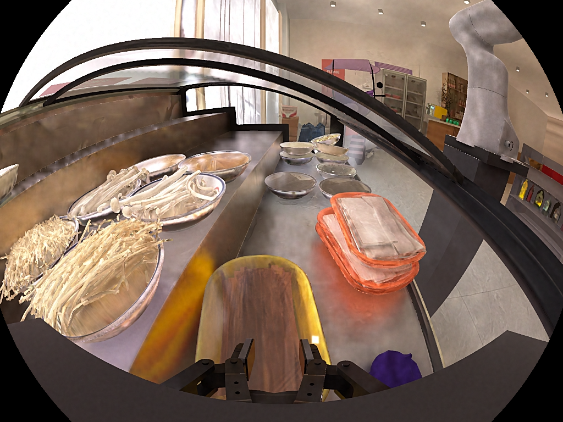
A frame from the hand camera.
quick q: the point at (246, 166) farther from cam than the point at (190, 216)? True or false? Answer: true
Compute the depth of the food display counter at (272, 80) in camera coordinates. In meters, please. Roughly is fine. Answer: 0.21
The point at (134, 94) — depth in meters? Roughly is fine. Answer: 0.59
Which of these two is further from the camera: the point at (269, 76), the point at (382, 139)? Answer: point at (382, 139)
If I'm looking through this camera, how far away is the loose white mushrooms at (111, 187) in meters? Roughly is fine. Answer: 0.23
